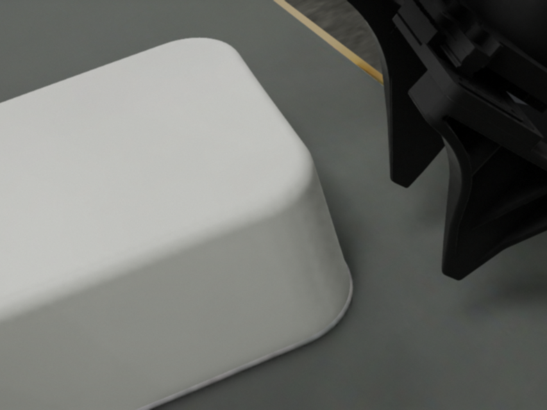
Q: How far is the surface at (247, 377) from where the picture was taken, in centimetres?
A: The camera is 43.5 cm from the surface at (247, 377).
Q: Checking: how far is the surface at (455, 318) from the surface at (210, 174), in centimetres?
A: I'd say 14.8 cm.
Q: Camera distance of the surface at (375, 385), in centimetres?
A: Maybe 41.7 cm.
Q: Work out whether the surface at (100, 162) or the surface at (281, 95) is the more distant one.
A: The surface at (281, 95) is more distant.
